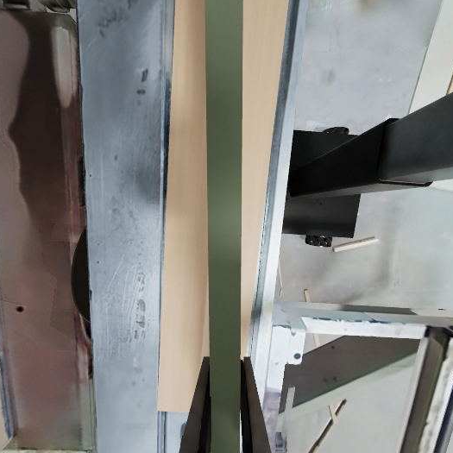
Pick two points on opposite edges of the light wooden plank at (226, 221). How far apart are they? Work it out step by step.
Actual size ~ 1.5 cm
Edges: (208, 221), (241, 221)
Size in the image = 241 - 208 = 33 px
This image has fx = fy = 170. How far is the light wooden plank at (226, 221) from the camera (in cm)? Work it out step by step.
Distance = focal length * actual size / size in the image = 170 * 1.5 / 33 = 7.7 cm
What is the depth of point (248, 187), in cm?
28.9
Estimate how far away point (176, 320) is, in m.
0.321
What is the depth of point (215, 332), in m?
0.080
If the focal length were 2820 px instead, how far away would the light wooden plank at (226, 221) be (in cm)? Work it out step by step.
Distance = focal length * actual size / size in the image = 2820 * 1.5 / 33 = 128.2 cm
